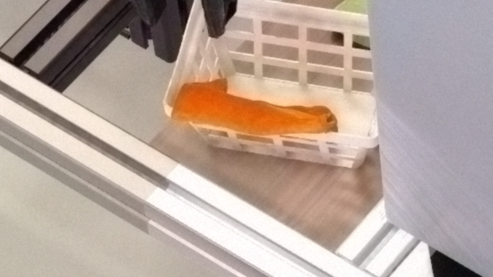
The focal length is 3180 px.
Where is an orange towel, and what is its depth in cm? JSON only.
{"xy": [210, 103], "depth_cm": 206.2}
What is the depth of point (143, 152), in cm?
209.5
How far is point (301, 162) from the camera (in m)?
2.131
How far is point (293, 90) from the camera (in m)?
2.166
